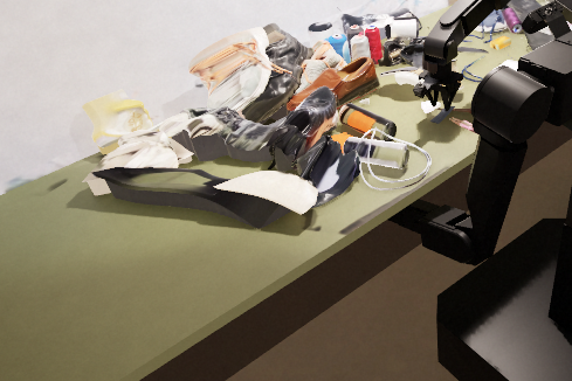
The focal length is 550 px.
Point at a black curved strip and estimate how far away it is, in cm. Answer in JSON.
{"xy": [198, 181], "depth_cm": 133.0}
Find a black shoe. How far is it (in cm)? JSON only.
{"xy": [301, 133], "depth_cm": 136.9}
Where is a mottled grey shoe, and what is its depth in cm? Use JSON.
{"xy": [229, 127], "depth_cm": 144.7}
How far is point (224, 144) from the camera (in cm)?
147.0
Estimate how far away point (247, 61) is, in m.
1.523
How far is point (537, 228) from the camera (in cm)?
179.6
